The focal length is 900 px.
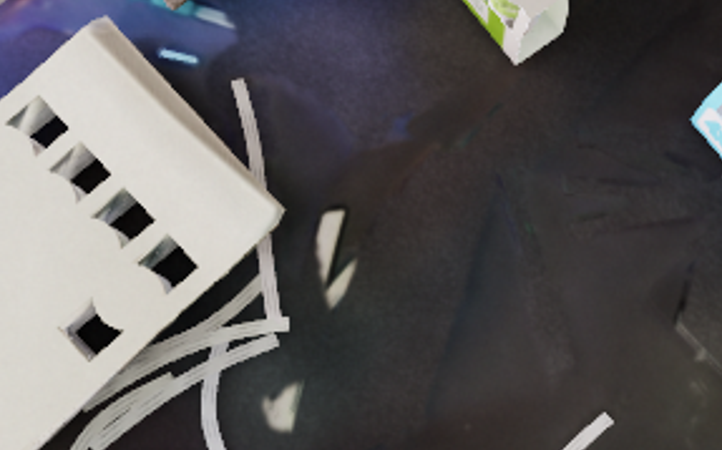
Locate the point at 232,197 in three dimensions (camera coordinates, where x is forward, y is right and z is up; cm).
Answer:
(85.1, -11.3, 2.6)

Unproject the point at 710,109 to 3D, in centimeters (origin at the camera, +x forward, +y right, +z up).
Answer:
(82.6, 33.8, 11.2)

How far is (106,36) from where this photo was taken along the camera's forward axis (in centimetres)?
89.9

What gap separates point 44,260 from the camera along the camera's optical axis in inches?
34.27

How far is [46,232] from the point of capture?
0.88m

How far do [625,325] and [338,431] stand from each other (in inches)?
11.46

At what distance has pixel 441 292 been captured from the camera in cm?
87.2

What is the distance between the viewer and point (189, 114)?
2.857ft

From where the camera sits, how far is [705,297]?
2.770 ft

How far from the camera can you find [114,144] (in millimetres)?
882

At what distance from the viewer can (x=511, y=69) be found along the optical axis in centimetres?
91.7
